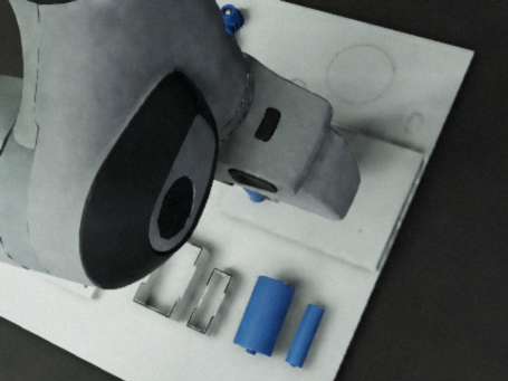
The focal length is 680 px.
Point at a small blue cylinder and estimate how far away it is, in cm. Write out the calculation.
Location: (307, 323)
Edge pixels: (292, 366), (316, 306)
Span in the image = sqrt((316 - 292)**2 + (366 - 306)**2) = 65 px
Physical span ~ 5.1 cm
Depth = focal length * physical span / span in the image = 680 * 5.1 / 65 = 53.4 cm
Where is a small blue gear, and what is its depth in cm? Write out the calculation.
Location: (233, 22)
Edge pixels: (226, 4), (239, 30)
Span in the image = sqrt((239 - 226)**2 + (30 - 4)**2) = 29 px
Physical span ~ 2.7 cm
Depth = focal length * physical span / span in the image = 680 * 2.7 / 29 = 63.3 cm
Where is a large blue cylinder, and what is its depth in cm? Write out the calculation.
Location: (271, 295)
Edge pixels: (250, 353), (278, 280)
Span in the image = sqrt((278 - 250)**2 + (353 - 280)**2) = 78 px
Physical span ~ 6.2 cm
Depth = focal length * physical span / span in the image = 680 * 6.2 / 78 = 54.1 cm
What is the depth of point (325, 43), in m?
0.641
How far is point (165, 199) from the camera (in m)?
0.320
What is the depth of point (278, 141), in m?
0.411
